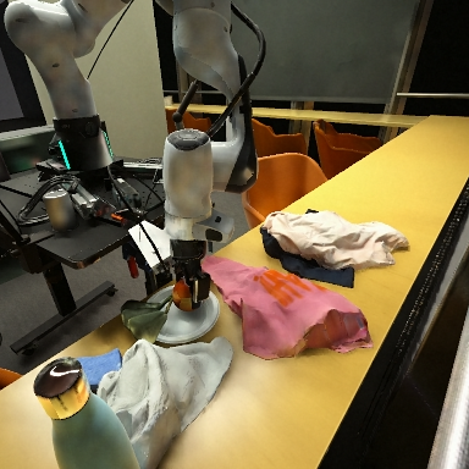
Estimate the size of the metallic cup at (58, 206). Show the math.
Real size ≈ 9.7 cm
Edge pixels: (53, 190), (67, 232)
Size in pixels = √((67 - 53)² + (232 - 190)²) = 44 px
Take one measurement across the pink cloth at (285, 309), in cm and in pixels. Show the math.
Real size ≈ 18.7 cm
Edge pixels: (273, 358), (295, 274)
Size in pixels = √((295 - 273)² + (358 - 274)²) = 87 px
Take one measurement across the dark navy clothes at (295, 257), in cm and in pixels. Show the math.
Real size ≈ 25.7 cm
Edge pixels: (262, 242), (354, 285)
Size in pixels = √((354 - 262)² + (285 - 242)²) = 102 px
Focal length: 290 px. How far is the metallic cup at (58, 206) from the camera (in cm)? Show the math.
Depth = focal length · real size / size in pixels = 290 · 9.7 / 44 = 63.9 cm
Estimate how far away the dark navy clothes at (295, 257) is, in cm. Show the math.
Depth = focal length · real size / size in pixels = 290 · 25.7 / 102 = 73.1 cm
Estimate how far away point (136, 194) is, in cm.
68.9
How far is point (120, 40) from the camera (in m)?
1.905
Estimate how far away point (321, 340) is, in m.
0.545
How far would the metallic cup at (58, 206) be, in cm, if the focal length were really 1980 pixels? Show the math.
Depth = focal length · real size / size in pixels = 1980 · 9.7 / 44 = 436.5 cm
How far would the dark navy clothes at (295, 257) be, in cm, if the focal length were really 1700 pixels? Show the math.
Depth = focal length · real size / size in pixels = 1700 · 25.7 / 102 = 428.3 cm
